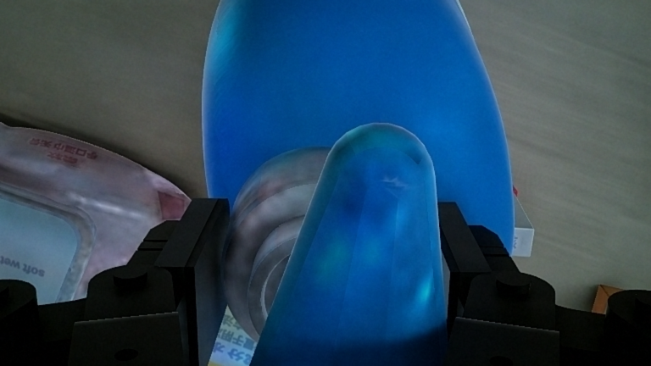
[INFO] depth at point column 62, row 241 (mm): 343
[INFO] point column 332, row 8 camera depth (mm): 159
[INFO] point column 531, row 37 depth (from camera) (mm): 351
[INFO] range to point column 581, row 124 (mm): 363
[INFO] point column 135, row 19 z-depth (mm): 352
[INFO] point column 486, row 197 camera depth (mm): 155
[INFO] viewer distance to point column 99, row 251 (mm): 356
